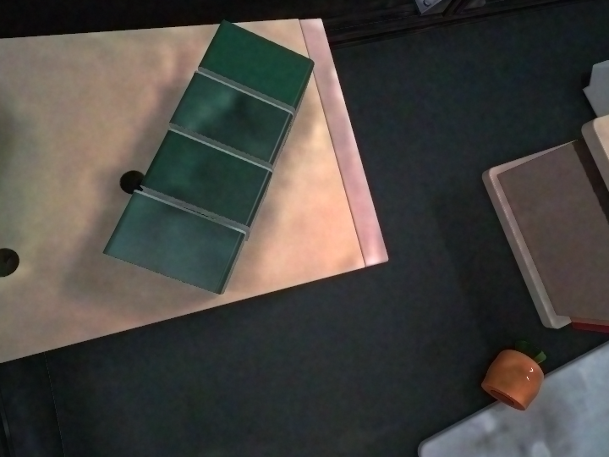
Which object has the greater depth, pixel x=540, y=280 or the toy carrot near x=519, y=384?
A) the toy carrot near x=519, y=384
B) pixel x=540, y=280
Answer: B)
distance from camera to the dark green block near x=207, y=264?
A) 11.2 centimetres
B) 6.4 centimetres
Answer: A)
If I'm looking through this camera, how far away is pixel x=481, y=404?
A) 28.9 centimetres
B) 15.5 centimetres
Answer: A)
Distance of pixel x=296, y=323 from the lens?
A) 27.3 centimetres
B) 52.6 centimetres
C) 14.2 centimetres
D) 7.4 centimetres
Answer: A)
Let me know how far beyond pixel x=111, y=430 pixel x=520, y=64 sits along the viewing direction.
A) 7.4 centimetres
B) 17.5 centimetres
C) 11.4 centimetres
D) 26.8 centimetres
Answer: C)
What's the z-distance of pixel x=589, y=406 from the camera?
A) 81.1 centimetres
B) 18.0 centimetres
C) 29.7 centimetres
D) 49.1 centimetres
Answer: C)
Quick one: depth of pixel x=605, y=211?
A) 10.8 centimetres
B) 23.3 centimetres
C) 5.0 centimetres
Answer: B)
